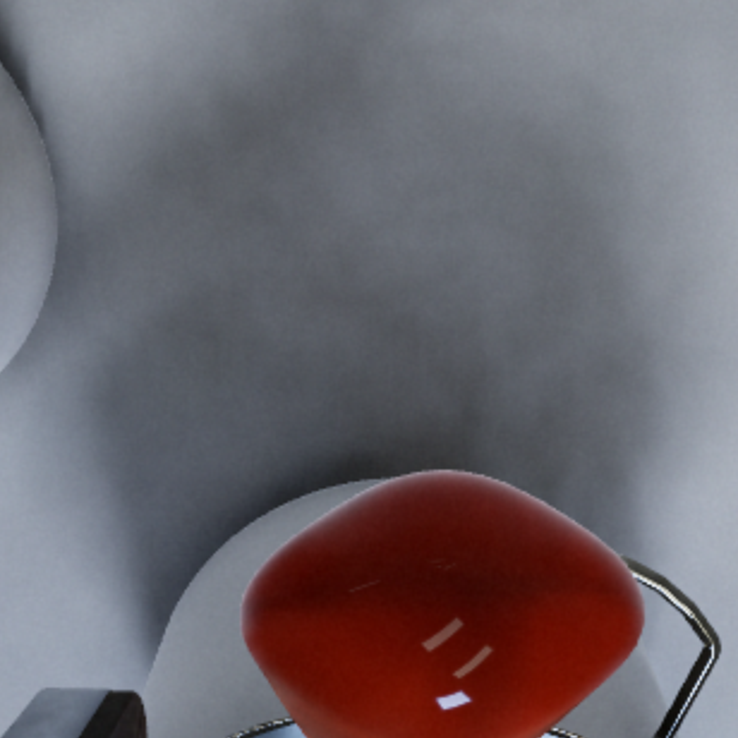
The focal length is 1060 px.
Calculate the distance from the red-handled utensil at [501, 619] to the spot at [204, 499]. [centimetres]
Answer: 15.2 cm
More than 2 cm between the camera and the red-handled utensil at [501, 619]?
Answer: yes
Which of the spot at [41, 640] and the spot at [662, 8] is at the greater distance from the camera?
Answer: the spot at [41, 640]
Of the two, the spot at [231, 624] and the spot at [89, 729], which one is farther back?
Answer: the spot at [231, 624]
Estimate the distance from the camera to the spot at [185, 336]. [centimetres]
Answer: 18.2 cm
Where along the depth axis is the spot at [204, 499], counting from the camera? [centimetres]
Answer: 19.2 cm
